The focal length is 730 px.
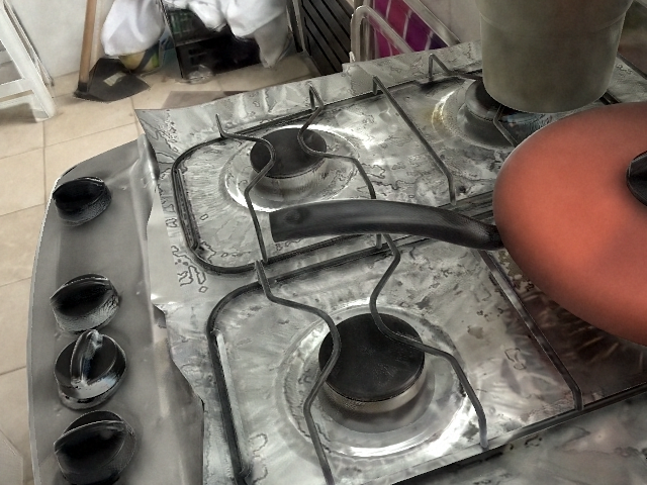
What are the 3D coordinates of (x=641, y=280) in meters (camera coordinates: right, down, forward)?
(0.182, 0.022, 0.415)

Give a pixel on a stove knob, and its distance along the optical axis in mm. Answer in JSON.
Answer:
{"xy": [86, 303], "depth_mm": 572}

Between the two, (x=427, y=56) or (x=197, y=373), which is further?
(x=427, y=56)

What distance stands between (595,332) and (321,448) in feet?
0.69

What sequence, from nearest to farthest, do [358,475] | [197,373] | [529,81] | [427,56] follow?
[358,475], [197,373], [529,81], [427,56]

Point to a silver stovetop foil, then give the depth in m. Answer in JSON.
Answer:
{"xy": [184, 128], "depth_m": 0.727}

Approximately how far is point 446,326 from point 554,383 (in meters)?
0.08

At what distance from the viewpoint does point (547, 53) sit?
0.57 metres

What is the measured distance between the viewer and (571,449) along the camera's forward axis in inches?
16.99

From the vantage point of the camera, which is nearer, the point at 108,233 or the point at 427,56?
the point at 108,233

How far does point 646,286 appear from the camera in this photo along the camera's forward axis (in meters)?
0.41

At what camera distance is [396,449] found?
45.0 cm

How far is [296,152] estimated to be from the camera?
64.4 cm

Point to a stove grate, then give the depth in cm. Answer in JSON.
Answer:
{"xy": [236, 466], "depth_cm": 44.6}

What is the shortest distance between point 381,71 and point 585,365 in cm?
40.2

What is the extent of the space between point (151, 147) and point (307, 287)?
268 millimetres

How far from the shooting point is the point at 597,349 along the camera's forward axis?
482mm

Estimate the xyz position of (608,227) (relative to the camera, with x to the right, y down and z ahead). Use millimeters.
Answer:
(173, -9, 440)

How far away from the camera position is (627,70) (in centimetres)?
69.7

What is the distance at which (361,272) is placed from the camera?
564 mm

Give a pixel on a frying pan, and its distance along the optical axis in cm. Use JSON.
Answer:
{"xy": [329, 221], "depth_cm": 43.4}
